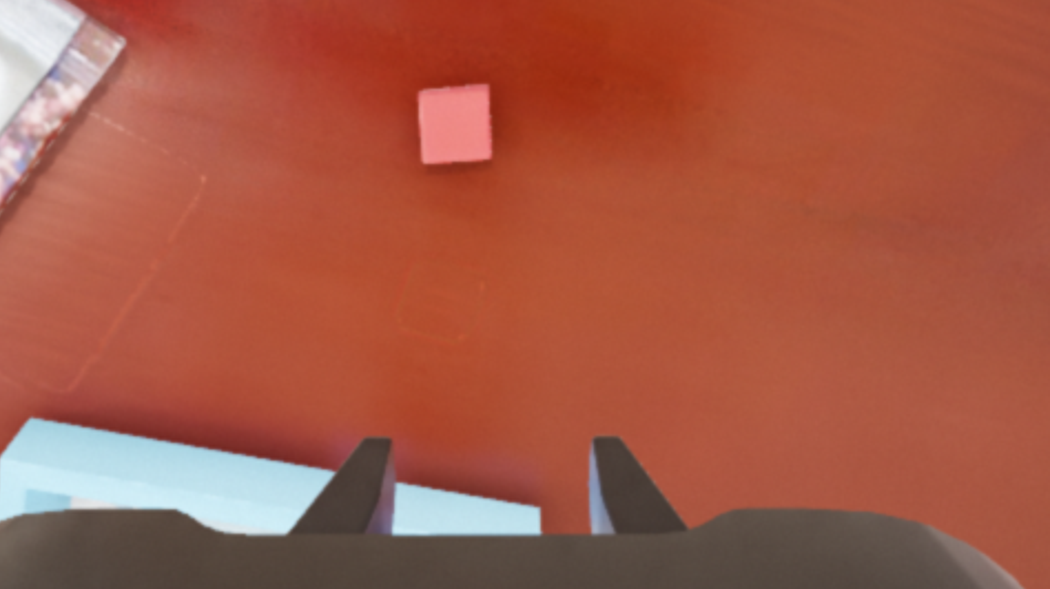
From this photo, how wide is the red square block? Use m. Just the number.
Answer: 0.016
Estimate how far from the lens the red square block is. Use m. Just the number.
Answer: 0.231
